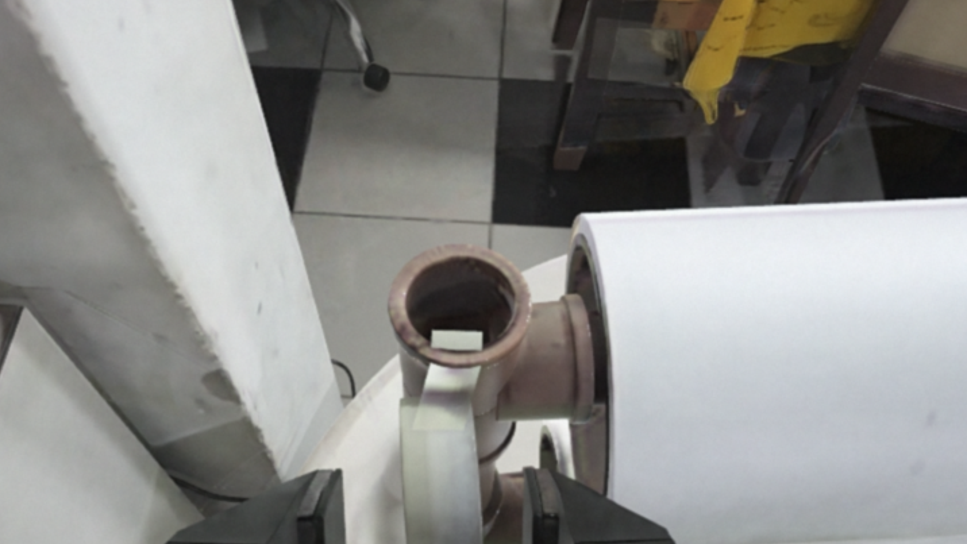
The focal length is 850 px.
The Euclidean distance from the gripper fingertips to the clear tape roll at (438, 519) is 0.9 centimetres.
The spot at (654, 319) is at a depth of 20.7 centimetres.
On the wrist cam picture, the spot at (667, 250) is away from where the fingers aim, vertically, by 5.1 centimetres up.
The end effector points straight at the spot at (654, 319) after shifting 5.2 centimetres to the right and 3.5 centimetres up.
